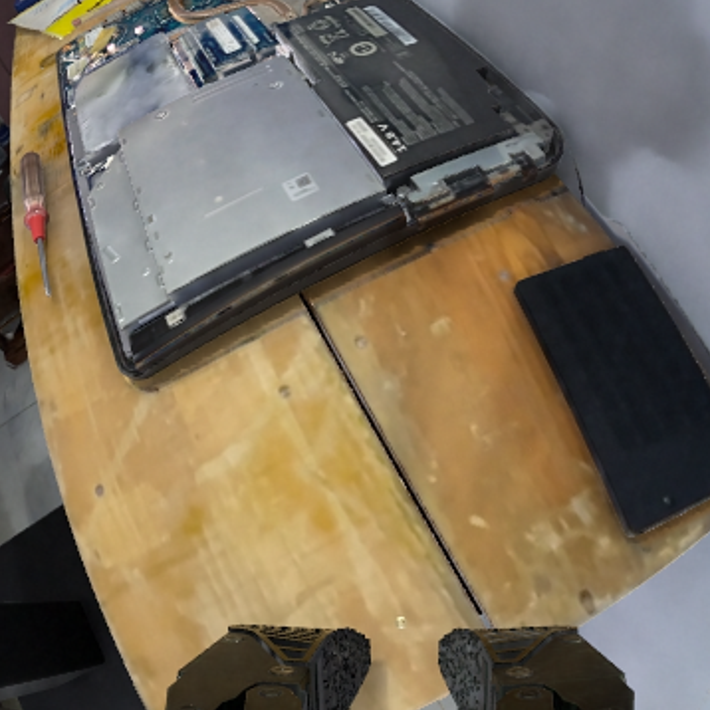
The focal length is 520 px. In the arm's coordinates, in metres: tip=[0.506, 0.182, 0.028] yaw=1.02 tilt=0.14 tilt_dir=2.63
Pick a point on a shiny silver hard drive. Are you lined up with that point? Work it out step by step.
Shiny silver hard drive: pixel (112, 92)
Going straight down, the gripper lands at: (405, 632)
Error right in the image ≈ -0.181 m
Error up in the image ≈ 0.287 m
Image right, in the arm's axes = (cos(yaw), sin(yaw)) = (cos(1.02), sin(1.02)) = (0.523, 0.852)
Image up, in the arm's axes = (-sin(yaw), cos(yaw)) = (-0.852, 0.523)
Move = error right × image right + error up × image up = -0.181 × (0.523, 0.852) + 0.287 × (-0.852, 0.523) = (-0.339, -0.004) m
Target = tip + move = (0.506, 0.182) + (-0.339, -0.004) = (0.167, 0.178) m
Distance to move = √((-0.339)² + (-0.004)²) = 0.339 m
Lined up (within 0.02 m)? 0.339 ≥ 0.02, so no
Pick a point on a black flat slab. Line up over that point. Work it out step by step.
Black flat slab: pixel (631, 395)
Going straight down, the gripper lands at: (405, 632)
Error right in the image ≈ 0.091 m
Error up in the image ≈ 0.087 m
Image right, in the arm's axes = (cos(yaw), sin(yaw)) = (cos(1.02), sin(1.02)) = (0.523, 0.852)
Image up, in the arm's axes = (-sin(yaw), cos(yaw)) = (-0.852, 0.523)
Move = error right × image right + error up × image up = 0.091 × (0.523, 0.852) + 0.087 × (-0.852, 0.523) = (-0.027, 0.123) m
Target = tip + move = (0.506, 0.182) + (-0.027, 0.123) = (0.479, 0.305) m
Distance to move = √((-0.027)² + 0.123²) = 0.126 m
Lined up before moving (within 0.02 m)? 0.126 ≥ 0.02, so no
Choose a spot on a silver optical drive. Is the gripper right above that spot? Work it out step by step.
Silver optical drive: pixel (252, 203)
Going straight down, the gripper lands at: (405, 632)
Error right in the image ≈ -0.065 m
Error up in the image ≈ 0.171 m
Image right, in the arm's axes = (cos(yaw), sin(yaw)) = (cos(1.02), sin(1.02)) = (0.523, 0.852)
Image up, in the arm's axes = (-sin(yaw), cos(yaw)) = (-0.852, 0.523)
Move = error right × image right + error up × image up = -0.065 × (0.523, 0.852) + 0.171 × (-0.852, 0.523) = (-0.180, 0.034) m
Target = tip + move = (0.506, 0.182) + (-0.180, 0.034) = (0.326, 0.216) m
Distance to move = √((-0.180)² + 0.034²) = 0.183 m
Lined up (within 0.02 m)? 0.183 ≥ 0.02, so no
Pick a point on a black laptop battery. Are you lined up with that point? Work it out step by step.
Black laptop battery: pixel (375, 70)
Going straight down, the gripper lands at: (405, 632)
Error right in the image ≈ -0.014 m
Error up in the image ≈ 0.261 m
Image right, in the arm's axes = (cos(yaw), sin(yaw)) = (cos(1.02), sin(1.02)) = (0.523, 0.852)
Image up, in the arm's axes = (-sin(yaw), cos(yaw)) = (-0.852, 0.523)
Move = error right × image right + error up × image up = -0.014 × (0.523, 0.852) + 0.261 × (-0.852, 0.523) = (-0.230, 0.125) m
Target = tip + move = (0.506, 0.182) + (-0.230, 0.125) = (0.276, 0.307) m
Distance to move = √((-0.230)² + 0.125²) = 0.262 m
Lined up (within 0.02 m)? 0.262 ≥ 0.02, so no
